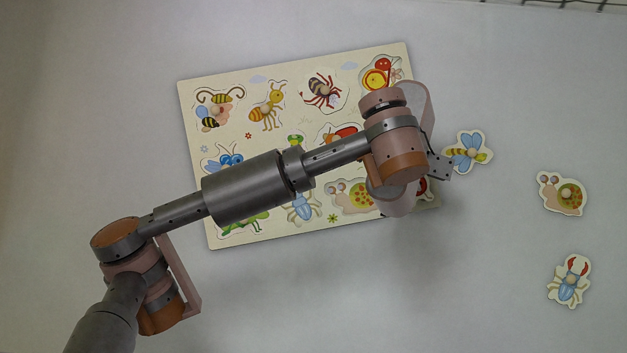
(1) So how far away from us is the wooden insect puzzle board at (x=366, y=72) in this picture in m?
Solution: 2.15m
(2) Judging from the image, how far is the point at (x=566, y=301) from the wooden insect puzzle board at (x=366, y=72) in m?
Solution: 0.39m
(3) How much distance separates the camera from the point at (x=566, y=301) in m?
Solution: 2.08m
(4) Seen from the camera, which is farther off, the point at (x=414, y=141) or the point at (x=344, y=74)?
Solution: The point at (x=344, y=74)
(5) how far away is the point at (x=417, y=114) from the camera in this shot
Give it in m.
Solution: 1.93m
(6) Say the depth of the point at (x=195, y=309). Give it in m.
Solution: 1.86m
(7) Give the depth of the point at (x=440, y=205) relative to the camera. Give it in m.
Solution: 2.11m
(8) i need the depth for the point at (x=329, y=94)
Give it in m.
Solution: 2.14m
